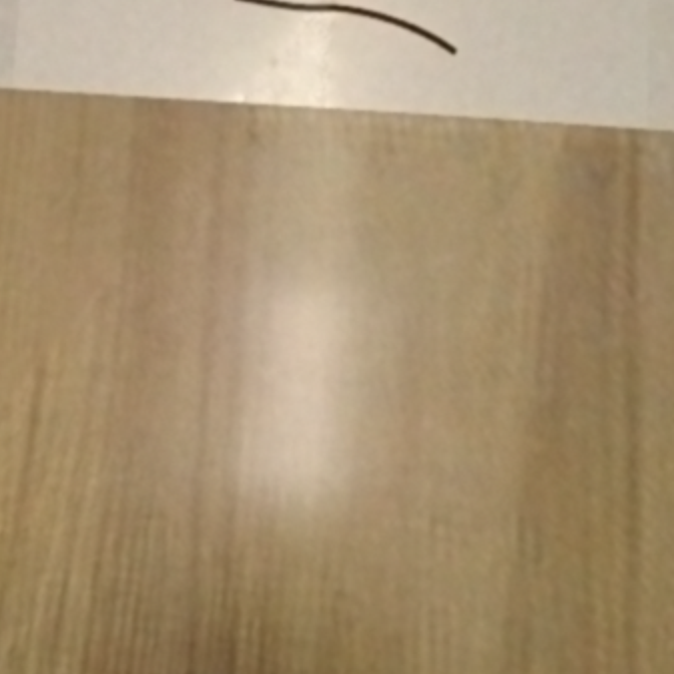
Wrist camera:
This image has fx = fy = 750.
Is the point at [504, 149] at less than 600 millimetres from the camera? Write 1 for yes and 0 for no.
1
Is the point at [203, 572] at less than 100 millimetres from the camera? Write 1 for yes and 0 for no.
0
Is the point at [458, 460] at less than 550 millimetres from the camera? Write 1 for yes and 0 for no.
1
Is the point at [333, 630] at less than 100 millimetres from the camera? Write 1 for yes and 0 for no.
0
